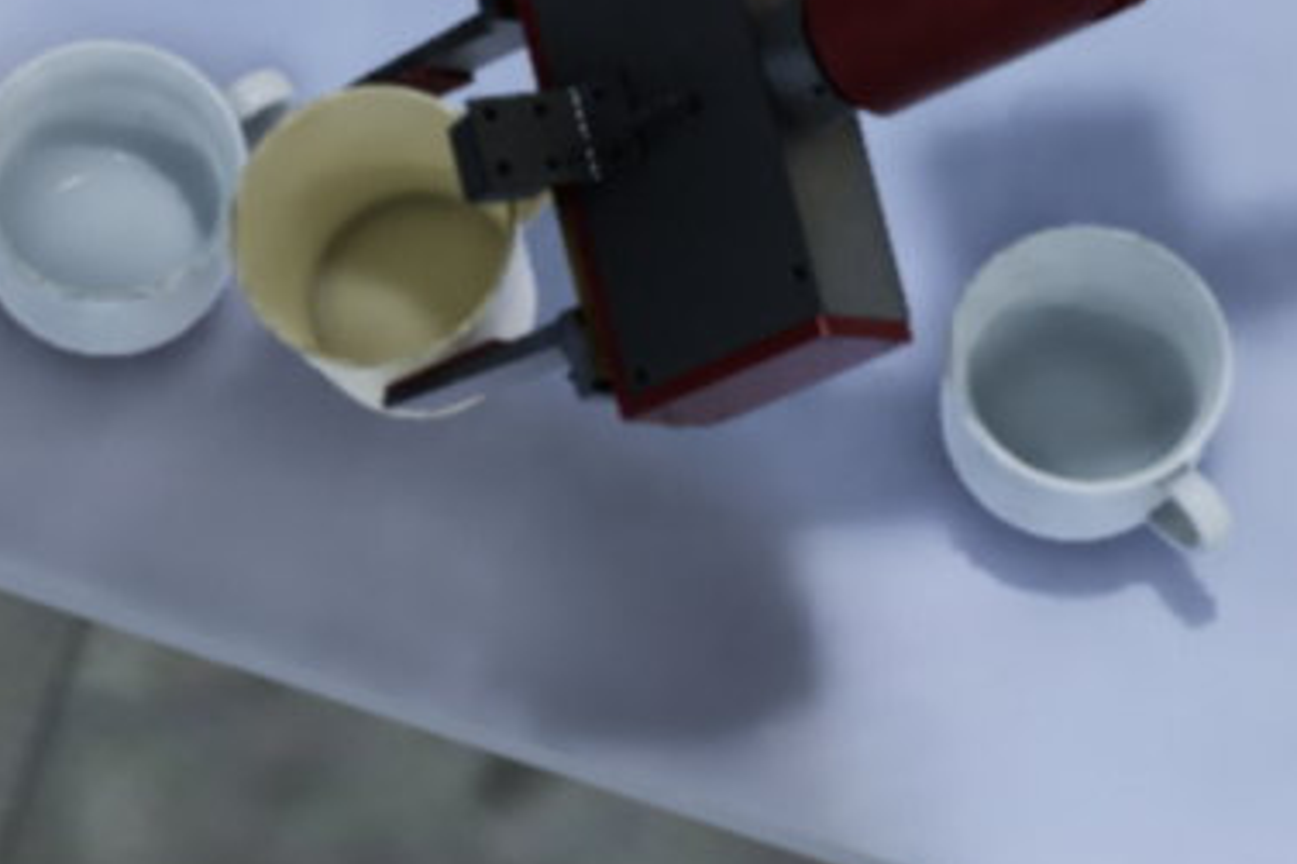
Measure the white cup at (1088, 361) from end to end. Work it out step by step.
True span ≈ 9.4 cm
Endpoints: (1088, 224), (1088, 540)
Span in pixels = 540 − 224 = 316 px
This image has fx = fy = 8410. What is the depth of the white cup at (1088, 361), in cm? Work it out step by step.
Depth = focal length × true span ÷ span in pixels = 8410 × 9.4 ÷ 316 = 250.2 cm
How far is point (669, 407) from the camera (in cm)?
232.6
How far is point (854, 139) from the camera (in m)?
2.326
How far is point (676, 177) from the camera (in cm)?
231.8
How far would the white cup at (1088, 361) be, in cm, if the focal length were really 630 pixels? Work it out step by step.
Depth = focal length × true span ÷ span in pixels = 630 × 9.4 ÷ 316 = 18.7 cm
